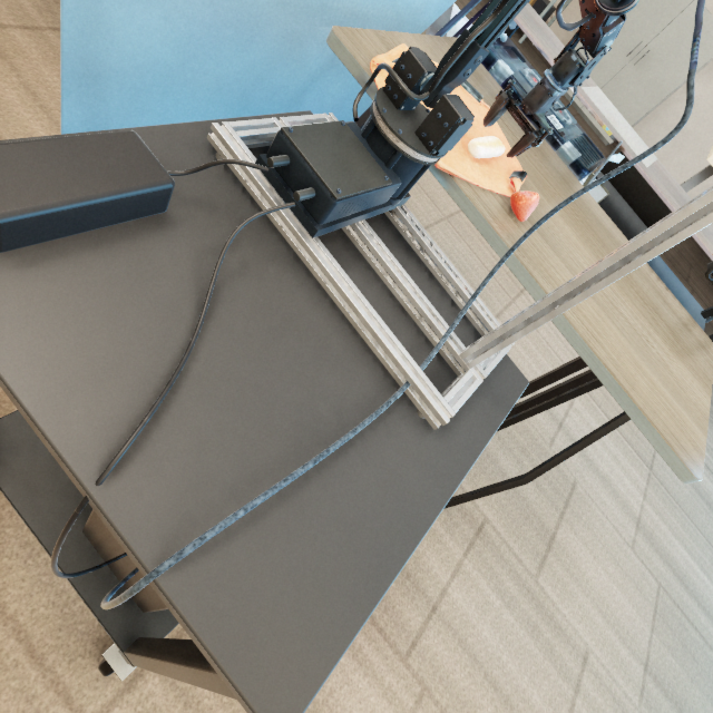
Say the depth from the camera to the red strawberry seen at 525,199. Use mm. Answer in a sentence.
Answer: Judging by eye, the red strawberry seen at 525,199 is 665 millimeters from the camera.
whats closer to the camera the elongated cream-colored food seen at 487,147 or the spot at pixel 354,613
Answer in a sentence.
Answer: Of the elongated cream-colored food seen at 487,147 and the spot at pixel 354,613, the one in front from the camera's view is the spot at pixel 354,613.
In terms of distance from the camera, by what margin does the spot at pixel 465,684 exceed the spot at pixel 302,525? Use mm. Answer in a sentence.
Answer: The spot at pixel 465,684 sits deeper in the scene than the spot at pixel 302,525, by 782 millimeters.
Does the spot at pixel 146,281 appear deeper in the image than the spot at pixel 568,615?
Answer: No
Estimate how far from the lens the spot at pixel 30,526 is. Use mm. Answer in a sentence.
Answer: The spot at pixel 30,526 has a depth from the camera of 705 millimeters.
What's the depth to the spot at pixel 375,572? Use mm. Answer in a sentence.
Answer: Seen from the camera, the spot at pixel 375,572 lies at a depth of 360 millimeters.
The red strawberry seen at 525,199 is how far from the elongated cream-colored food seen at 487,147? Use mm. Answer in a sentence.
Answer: Measured point to point, the elongated cream-colored food seen at 487,147 and the red strawberry seen at 525,199 are 106 millimeters apart.
